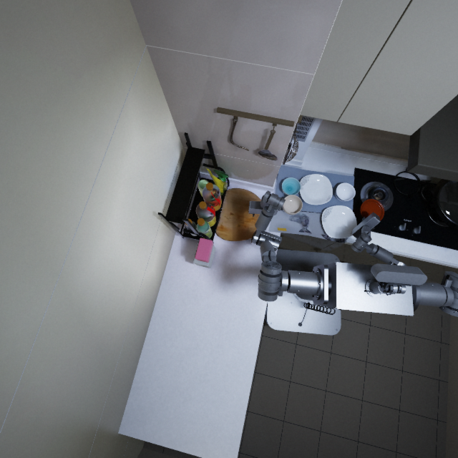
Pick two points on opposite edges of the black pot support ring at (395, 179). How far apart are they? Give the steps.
Actual size ≈ 17.3 cm
Edge pixels: (395, 176), (420, 189)
Size in the image = √((420 - 395)² + (189 - 176)²) = 28 px
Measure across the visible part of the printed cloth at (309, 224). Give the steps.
Actual size ≈ 15.2 cm
Edge pixels: (308, 235), (311, 212)
Size in the image = √((311 - 308)² + (235 - 212)²) = 23 px
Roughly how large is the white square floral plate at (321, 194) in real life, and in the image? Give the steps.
Actual size ≈ 20.3 cm
Edge pixels: (300, 189), (332, 189)
Size in the image = 332 - 300 = 32 px
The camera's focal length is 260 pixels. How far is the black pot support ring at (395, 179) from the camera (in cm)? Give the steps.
Depth = focal length · actual size / size in the image = 260 · 17.3 / 28 = 160.6 cm
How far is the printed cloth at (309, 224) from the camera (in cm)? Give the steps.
Depth = focal length · actual size / size in the image = 260 · 15.2 / 23 = 171.8 cm
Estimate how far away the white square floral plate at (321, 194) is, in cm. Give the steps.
Depth = focal length · actual size / size in the image = 260 · 20.3 / 32 = 164.9 cm
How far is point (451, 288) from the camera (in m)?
1.020
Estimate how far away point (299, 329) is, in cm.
185.8
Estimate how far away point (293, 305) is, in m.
1.897
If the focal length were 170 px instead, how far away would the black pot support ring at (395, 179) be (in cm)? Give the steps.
Depth = focal length · actual size / size in the image = 170 · 17.3 / 28 = 105.0 cm
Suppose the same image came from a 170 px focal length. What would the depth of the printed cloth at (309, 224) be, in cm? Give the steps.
Depth = focal length · actual size / size in the image = 170 · 15.2 / 23 = 112.3 cm
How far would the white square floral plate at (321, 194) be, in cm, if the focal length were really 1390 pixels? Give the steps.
Depth = focal length · actual size / size in the image = 1390 · 20.3 / 32 = 881.8 cm
